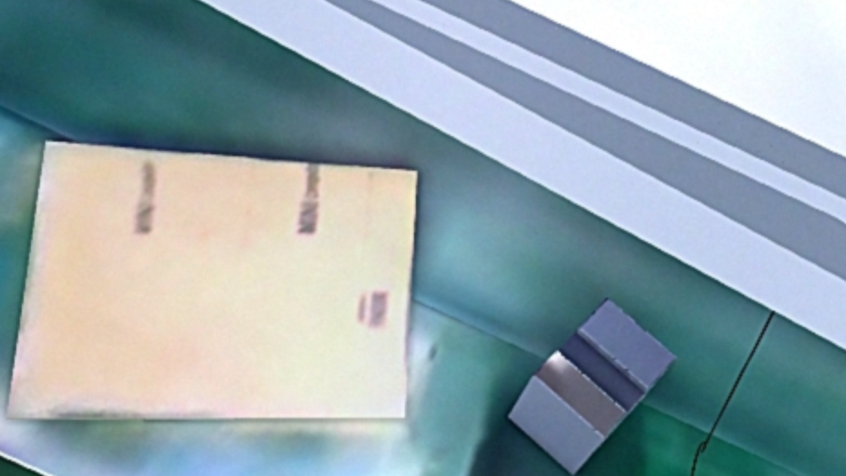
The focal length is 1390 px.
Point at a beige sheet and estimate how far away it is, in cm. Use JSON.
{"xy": [247, 277], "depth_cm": 189.0}
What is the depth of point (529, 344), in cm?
193.0
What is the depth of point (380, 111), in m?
2.029
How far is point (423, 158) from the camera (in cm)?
201.2
